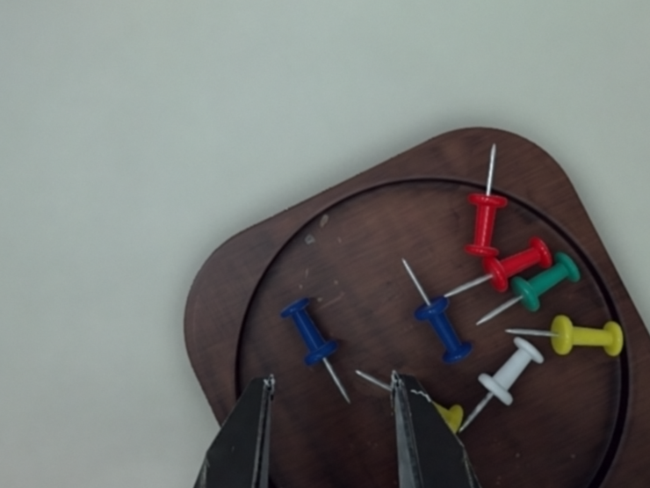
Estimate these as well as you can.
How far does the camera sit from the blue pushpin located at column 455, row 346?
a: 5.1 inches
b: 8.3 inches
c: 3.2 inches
a

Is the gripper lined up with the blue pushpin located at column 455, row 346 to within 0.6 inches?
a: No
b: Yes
a

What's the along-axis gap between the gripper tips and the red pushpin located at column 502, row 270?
0.9 inches

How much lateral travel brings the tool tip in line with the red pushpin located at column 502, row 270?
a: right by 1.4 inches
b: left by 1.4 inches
a

